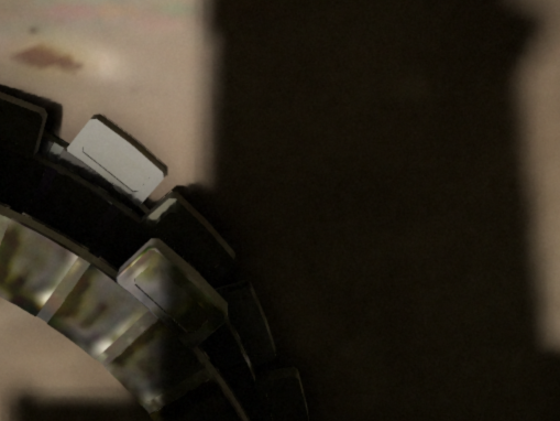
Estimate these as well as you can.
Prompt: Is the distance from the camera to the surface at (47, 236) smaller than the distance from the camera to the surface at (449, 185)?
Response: yes

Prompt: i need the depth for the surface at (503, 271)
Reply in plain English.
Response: Around 0.116 metres.

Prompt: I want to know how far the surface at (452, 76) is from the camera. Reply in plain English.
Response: The depth is 0.106 metres.

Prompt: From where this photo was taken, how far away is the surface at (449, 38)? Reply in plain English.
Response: 0.104 metres.

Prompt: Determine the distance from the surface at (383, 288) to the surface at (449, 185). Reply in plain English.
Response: Somewhere around 0.017 metres.

